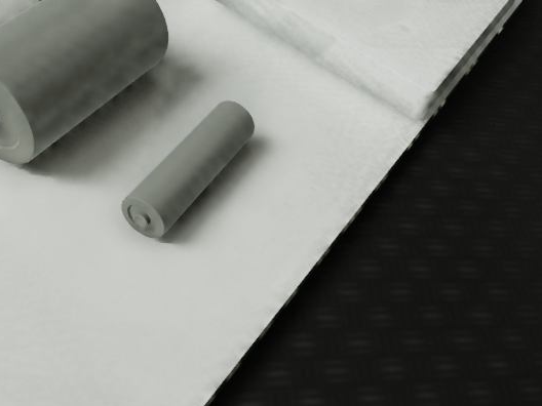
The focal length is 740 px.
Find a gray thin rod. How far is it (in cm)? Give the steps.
Pixel: (151, 203)
Edge pixels: (171, 151), (207, 185)
Apparent span = √((207 - 171)² + (185 - 151)²) = 50 px
Physical span ≈ 1.4 cm
Distance from the camera = focal length × physical span / apparent span = 740 × 1.4 / 50 = 20.7 cm
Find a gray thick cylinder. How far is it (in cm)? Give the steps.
Pixel: (34, 65)
Edge pixels: (25, 9), (88, 115)
Apparent span = √((88 - 25)² + (115 - 9)²) = 123 px
Physical span ≈ 3.2 cm
Distance from the camera = focal length × physical span / apparent span = 740 × 3.2 / 123 = 19.3 cm
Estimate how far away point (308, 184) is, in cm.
23.2
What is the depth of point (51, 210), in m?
0.202
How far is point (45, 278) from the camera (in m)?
0.189
